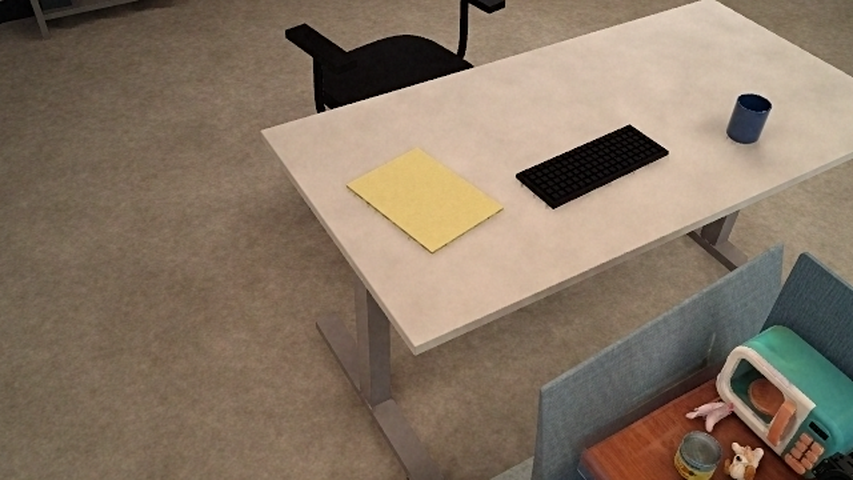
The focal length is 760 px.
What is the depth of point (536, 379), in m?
2.202
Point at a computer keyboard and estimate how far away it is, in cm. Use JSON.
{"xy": [545, 178], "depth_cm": 169.3}
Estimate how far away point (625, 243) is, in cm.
157.7
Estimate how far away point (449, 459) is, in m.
2.009
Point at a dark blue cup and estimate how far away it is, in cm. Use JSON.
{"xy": [748, 110], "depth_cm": 177.4}
